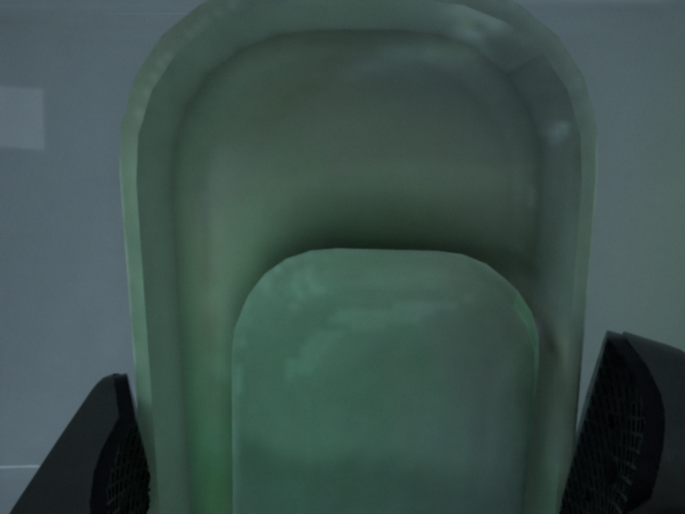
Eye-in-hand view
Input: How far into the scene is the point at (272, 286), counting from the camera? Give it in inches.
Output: 4.2 in.
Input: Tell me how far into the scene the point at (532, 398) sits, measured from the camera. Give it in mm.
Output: 110 mm.
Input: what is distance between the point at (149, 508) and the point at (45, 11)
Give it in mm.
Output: 156 mm.
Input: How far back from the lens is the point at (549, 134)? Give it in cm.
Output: 11.2 cm.
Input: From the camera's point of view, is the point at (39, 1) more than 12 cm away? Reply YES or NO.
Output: YES.
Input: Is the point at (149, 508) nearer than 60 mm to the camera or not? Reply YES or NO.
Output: NO.
